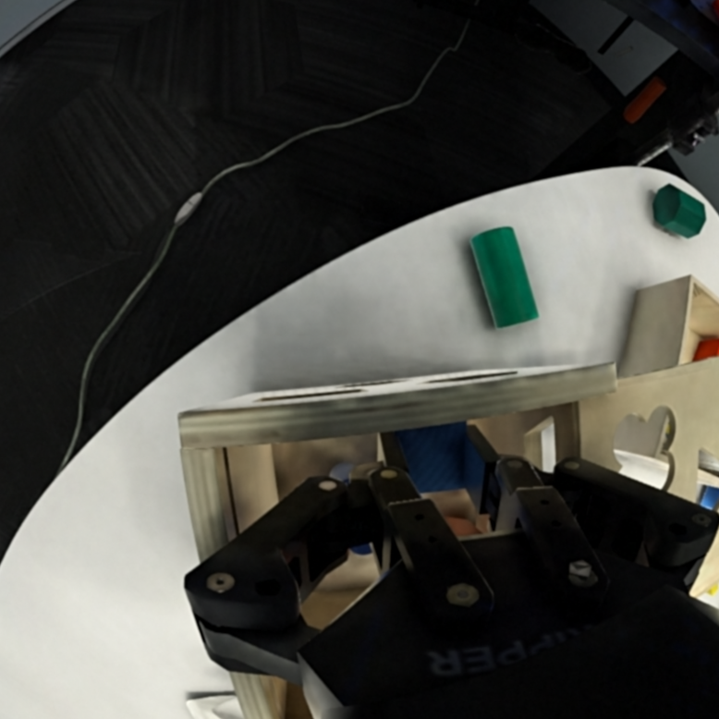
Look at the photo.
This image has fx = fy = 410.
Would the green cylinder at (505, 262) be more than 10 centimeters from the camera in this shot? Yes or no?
yes
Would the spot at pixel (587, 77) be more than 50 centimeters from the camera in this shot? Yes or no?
yes
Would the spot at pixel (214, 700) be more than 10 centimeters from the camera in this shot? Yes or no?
yes
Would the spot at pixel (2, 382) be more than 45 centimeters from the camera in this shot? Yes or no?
yes
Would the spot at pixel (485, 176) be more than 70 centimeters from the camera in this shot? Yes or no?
yes
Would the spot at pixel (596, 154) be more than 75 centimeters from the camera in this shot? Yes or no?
no
